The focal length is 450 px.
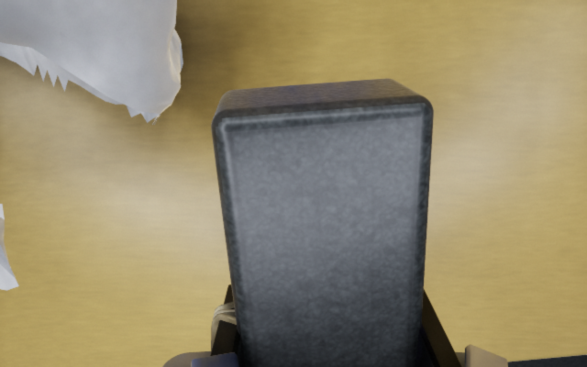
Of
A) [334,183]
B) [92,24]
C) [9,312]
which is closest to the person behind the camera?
[334,183]

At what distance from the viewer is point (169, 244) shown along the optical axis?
239 mm

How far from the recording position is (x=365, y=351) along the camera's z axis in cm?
12.1

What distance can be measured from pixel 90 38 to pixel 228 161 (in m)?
0.06

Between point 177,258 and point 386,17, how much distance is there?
0.16 meters

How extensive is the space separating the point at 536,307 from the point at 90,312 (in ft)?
0.83

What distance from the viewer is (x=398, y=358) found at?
12.2cm

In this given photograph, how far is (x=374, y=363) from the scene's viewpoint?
122mm

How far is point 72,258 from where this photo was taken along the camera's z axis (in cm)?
24.1

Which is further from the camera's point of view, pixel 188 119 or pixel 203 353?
pixel 188 119

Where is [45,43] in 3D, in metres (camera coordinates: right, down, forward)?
(-0.068, -0.039, 0.123)

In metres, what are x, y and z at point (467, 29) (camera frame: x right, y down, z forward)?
(0.078, -0.069, 0.201)

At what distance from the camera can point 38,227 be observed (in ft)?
0.77

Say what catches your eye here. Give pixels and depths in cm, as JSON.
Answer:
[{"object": "dark grey eraser", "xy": [341, 251], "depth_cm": 10.8}]

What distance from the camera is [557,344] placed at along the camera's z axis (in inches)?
10.36

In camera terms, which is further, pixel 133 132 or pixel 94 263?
pixel 94 263

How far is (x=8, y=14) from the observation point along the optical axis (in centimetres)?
11.0

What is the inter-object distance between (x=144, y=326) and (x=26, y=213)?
0.09 m
